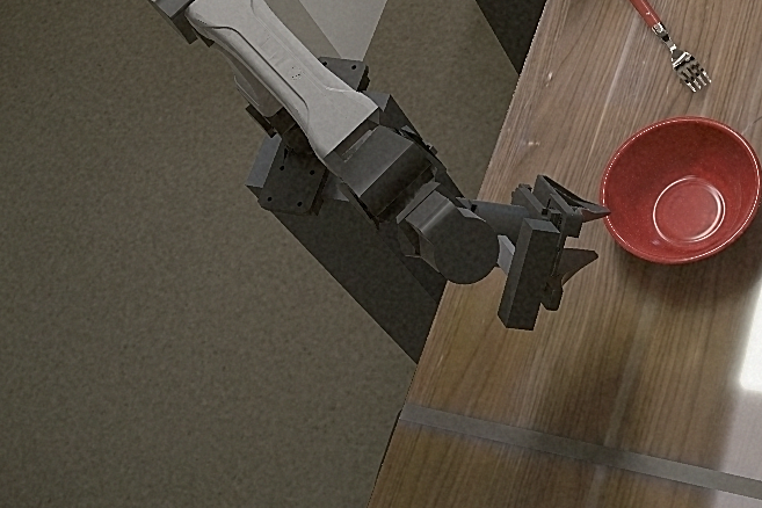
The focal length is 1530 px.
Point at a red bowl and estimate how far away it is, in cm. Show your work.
Pixel: (691, 202)
Endpoints: (622, 248), (738, 132)
Size in pixels = sqrt((738 - 622)^2 + (248 - 132)^2) = 164 px
Real size: about 16.3 cm
Distance from the camera = focal length * real size / size in pixels = 1530 * 16.3 / 164 = 152.1 cm
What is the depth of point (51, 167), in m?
3.069
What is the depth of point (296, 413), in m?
2.588
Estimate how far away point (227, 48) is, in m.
1.334
